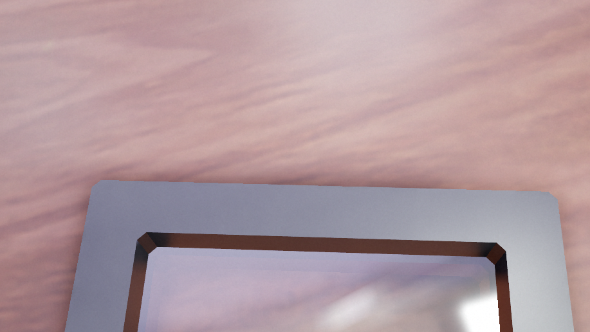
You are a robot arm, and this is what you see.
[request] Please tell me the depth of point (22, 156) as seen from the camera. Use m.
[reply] I'd estimate 0.130 metres.
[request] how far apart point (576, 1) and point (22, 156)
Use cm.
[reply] approx 11.8 centimetres
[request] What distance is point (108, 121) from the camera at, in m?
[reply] That's 0.132 metres.
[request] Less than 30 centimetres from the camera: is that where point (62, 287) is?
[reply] yep
